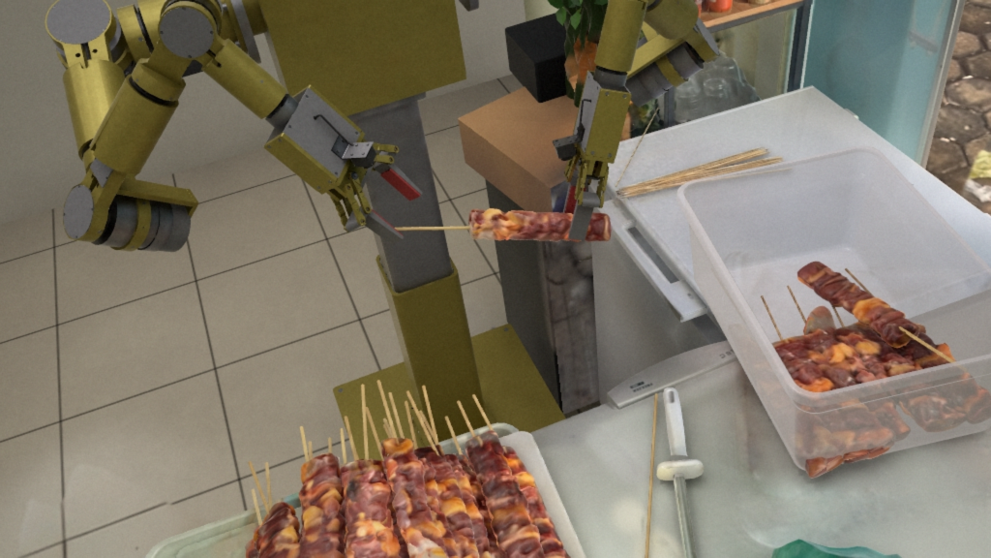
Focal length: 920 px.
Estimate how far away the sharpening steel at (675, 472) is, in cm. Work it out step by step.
True size ≈ 6.0 cm
Edges: (657, 471), (701, 474)
Apparent size = √((701 − 657)² + (474 − 471)²) = 44 px
Depth = focal length × true size / apparent size = 920 × 6.0 / 44 = 125.5 cm
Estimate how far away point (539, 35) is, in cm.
220.0
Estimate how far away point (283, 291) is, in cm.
310.9
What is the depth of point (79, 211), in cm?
117.8
